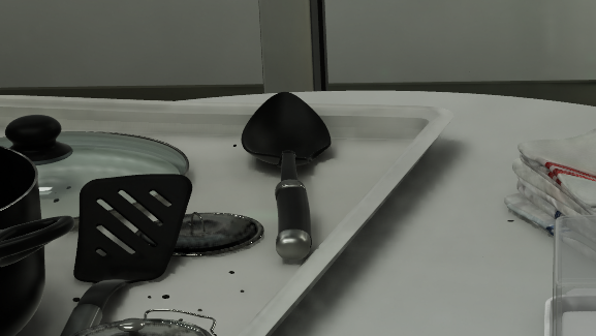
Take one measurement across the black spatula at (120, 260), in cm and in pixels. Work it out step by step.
Actual size ≈ 7.1 cm
Edge pixels: (76, 253), (166, 268)
Apparent size = √((166 − 76)² + (268 − 253)²) = 91 px
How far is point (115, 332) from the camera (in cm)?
141.1
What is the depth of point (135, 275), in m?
1.62
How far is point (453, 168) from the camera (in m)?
1.87
